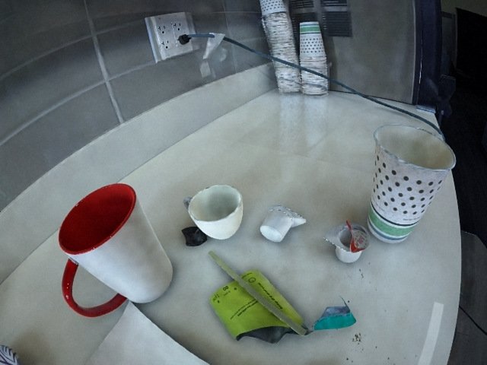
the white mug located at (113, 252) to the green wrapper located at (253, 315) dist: 127mm
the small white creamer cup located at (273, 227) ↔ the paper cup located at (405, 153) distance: 177mm
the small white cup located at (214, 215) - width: 55mm
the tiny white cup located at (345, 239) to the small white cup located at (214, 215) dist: 162mm
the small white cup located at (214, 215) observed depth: 278mm
